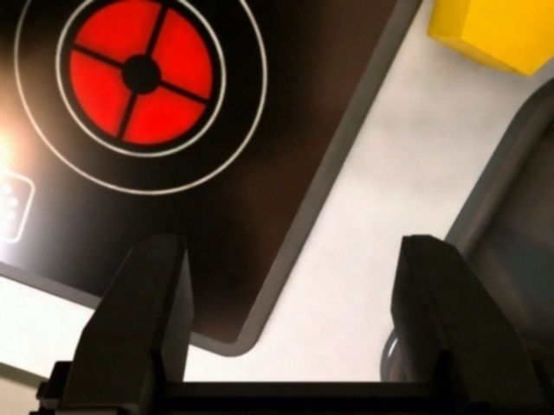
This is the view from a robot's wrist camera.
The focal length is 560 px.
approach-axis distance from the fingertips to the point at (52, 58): 9.0 cm
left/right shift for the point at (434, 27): 5.1 cm right
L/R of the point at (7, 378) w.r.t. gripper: Left
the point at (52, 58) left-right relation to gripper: Left
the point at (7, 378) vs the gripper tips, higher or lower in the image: Lower
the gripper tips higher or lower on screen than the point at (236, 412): Higher
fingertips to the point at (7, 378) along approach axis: 12.5 cm
